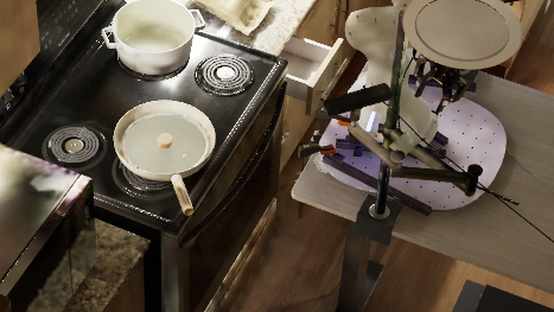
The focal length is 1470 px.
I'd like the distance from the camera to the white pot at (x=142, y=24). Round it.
4.5 meters
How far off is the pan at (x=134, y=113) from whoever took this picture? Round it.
4.3 meters
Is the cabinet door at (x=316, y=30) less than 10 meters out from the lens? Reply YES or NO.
YES
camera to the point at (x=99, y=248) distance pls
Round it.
4.0 meters
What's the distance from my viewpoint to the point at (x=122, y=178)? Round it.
4.2 meters
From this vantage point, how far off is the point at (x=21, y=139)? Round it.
4.2 meters
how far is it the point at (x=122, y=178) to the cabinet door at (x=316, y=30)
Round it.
1.2 meters
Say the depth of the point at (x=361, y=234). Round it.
3.9 meters
